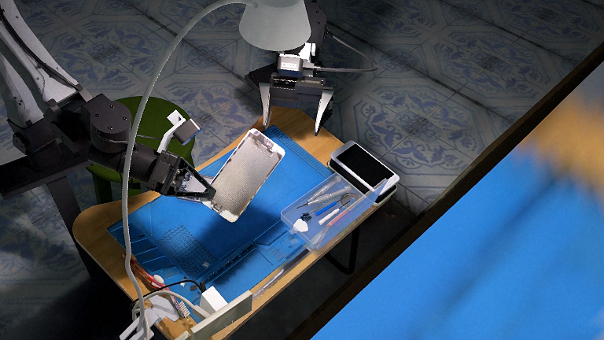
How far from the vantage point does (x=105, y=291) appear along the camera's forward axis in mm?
1391

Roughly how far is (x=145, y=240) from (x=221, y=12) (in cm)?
160.8

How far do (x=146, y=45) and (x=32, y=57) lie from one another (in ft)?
4.749

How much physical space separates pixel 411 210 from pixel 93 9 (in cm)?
170.0

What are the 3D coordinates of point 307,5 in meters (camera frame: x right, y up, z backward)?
(0.011, 0.299, -0.921)

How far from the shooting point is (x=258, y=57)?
2.144 m

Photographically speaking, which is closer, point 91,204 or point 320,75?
point 91,204

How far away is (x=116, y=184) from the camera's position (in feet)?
5.384

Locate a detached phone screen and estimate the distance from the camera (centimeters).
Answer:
(232, 198), 84.6 centimeters

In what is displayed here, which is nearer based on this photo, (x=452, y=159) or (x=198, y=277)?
(x=198, y=277)

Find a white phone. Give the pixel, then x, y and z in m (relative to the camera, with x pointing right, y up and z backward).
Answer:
[373, 171], at (0.158, -0.003, -1.113)

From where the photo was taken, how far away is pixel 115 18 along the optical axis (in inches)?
89.28

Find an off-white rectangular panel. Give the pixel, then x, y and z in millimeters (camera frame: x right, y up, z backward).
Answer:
(234, 306), at (-107, -217, -806)

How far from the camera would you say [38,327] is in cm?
131.2

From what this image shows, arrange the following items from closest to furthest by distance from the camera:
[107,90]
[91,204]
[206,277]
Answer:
[206,277], [91,204], [107,90]

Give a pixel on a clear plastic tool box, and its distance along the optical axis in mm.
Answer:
(324, 234), 946 mm

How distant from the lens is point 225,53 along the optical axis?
2.144m

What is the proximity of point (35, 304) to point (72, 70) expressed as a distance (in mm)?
1017

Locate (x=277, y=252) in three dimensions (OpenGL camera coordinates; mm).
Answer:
(-49, -163, -1008)

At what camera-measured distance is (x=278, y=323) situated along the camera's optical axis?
136.0 cm

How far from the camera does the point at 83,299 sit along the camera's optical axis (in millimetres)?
1372
